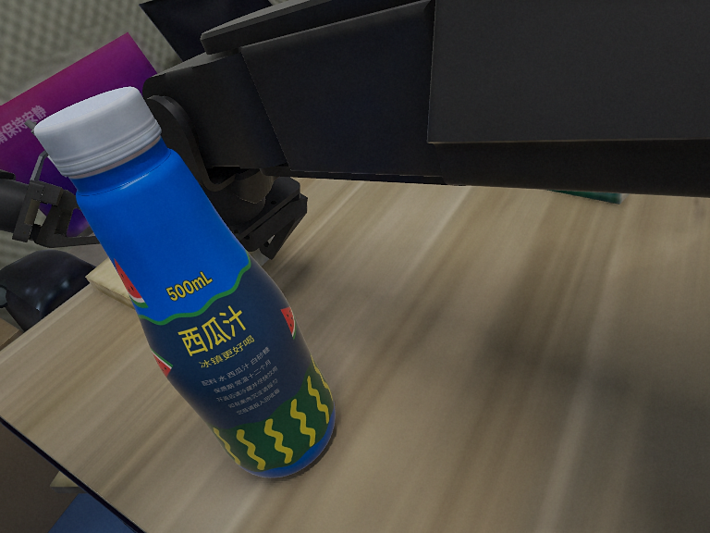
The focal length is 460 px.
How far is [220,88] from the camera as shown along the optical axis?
0.23 metres

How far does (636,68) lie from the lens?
0.10 m

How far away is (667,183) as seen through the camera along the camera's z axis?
114 millimetres

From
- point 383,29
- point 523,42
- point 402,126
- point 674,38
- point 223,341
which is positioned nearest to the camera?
point 674,38

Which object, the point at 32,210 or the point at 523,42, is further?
the point at 32,210

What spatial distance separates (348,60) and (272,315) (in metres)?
0.12

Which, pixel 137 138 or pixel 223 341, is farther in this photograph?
pixel 223 341

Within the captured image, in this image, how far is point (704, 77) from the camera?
0.318 feet

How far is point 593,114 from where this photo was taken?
0.11 m

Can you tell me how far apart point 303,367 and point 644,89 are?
7.81 inches

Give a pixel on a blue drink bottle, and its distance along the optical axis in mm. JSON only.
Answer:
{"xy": [266, 392], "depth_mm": 232}

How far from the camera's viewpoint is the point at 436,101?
140 mm

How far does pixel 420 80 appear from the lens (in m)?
0.16

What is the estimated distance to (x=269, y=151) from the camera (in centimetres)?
24.5

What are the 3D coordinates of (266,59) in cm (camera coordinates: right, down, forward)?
(-3.8, -8.9, 19.9)

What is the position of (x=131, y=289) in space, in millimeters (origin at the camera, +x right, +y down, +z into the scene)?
(-97, 10, 202)

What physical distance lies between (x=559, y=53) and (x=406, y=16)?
5.5 cm

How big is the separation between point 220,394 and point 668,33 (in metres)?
0.21
